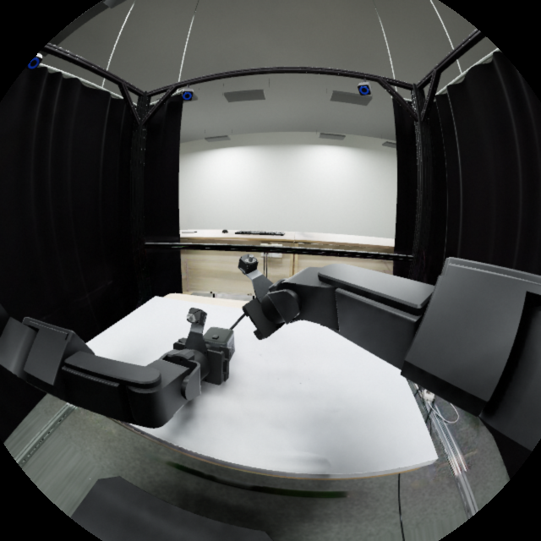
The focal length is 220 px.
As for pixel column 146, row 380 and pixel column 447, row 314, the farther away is pixel column 146, row 380.
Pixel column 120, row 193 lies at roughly 1422 mm from the camera.
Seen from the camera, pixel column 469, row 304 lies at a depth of 107 mm.
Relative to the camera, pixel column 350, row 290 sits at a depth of 214 mm.
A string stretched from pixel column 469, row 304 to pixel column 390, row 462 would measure 272 mm.
